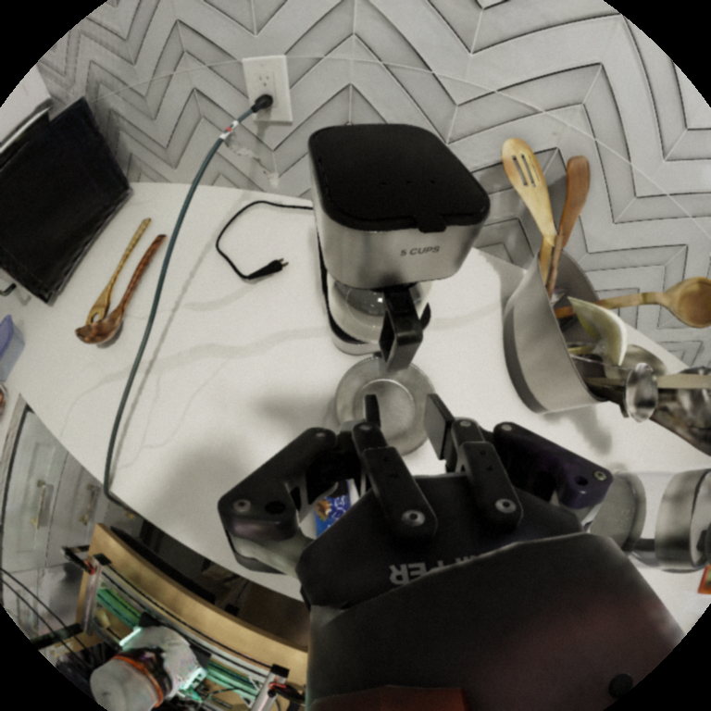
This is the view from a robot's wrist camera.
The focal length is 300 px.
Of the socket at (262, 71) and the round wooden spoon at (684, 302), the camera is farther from the socket.
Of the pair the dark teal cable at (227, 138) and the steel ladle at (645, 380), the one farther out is the dark teal cable.
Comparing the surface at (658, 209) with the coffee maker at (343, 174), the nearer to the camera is the coffee maker at (343, 174).
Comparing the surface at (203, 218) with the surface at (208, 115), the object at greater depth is the surface at (203, 218).
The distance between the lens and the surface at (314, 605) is 0.050 m.
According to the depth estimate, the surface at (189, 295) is 0.450 m from the camera.
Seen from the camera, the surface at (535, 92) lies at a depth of 0.216 m.
